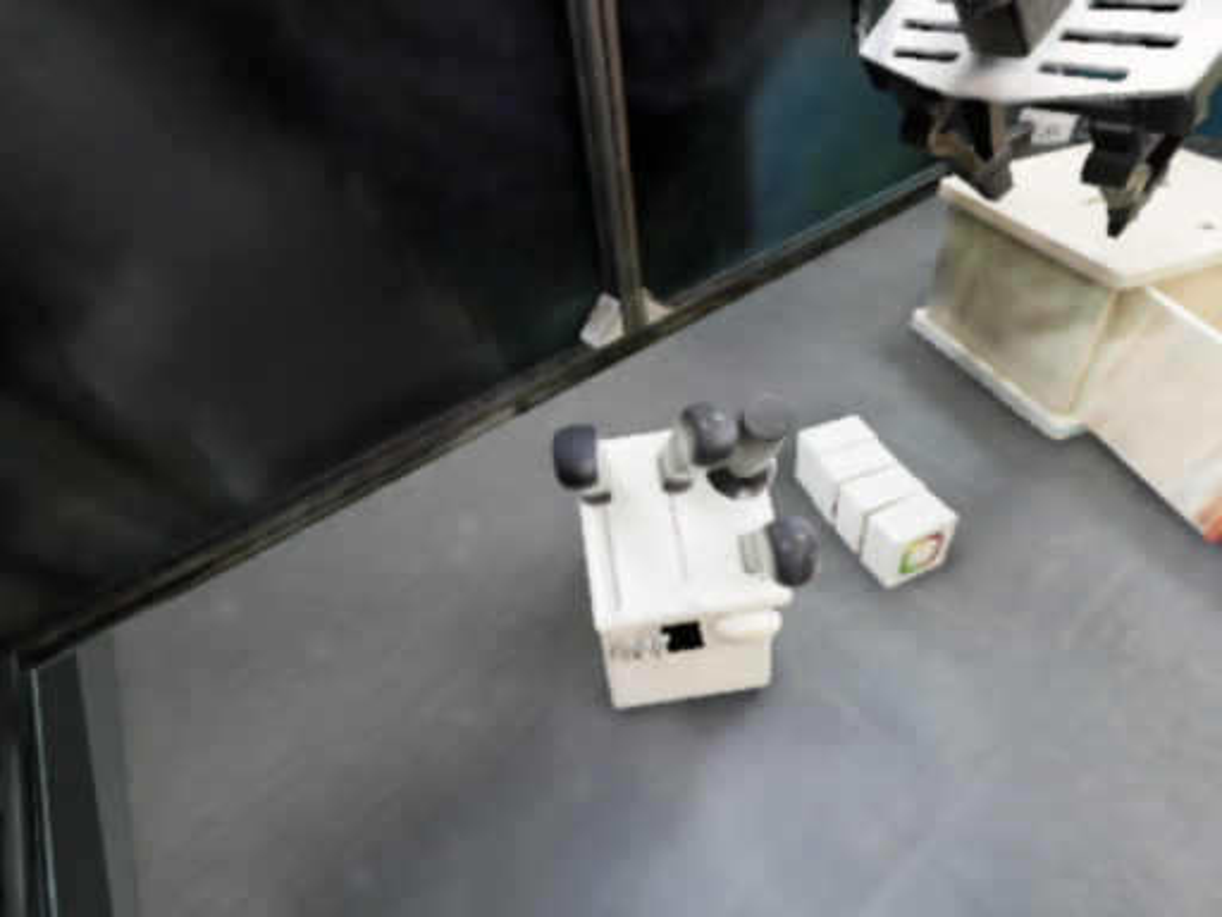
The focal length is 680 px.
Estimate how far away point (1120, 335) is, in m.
0.37
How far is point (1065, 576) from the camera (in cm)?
34.2
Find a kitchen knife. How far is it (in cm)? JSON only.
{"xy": [698, 442], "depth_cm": 19.2}
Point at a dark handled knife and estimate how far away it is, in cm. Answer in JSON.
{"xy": [571, 445], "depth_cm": 19.1}
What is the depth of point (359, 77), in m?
0.35
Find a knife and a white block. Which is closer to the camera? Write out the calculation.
Knife: at (786, 550), depth ≈ 18.1 cm
White block: at (886, 495), depth ≈ 34.6 cm
Compare the depths: 18.1 < 34.6
Closer to the camera: knife
